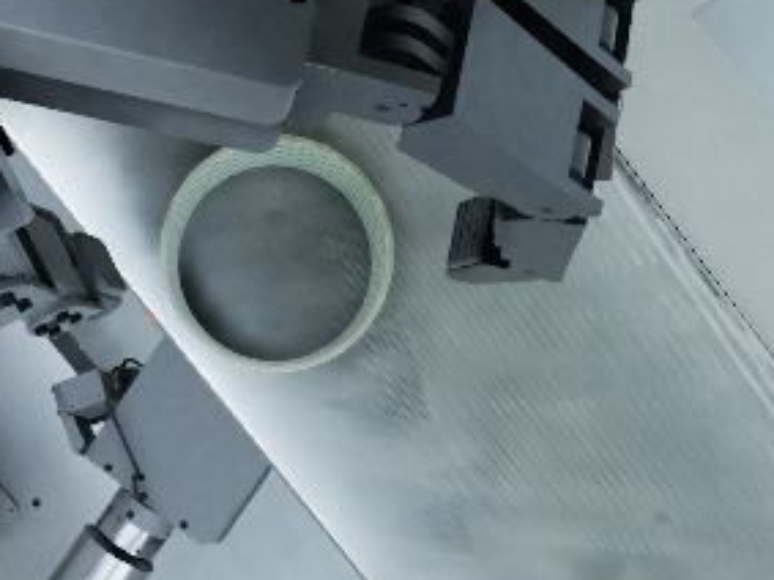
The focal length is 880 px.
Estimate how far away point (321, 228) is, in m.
0.35
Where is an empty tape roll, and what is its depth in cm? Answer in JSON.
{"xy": [228, 157], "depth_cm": 30.9}
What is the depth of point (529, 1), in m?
0.17
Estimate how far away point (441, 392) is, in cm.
35.4
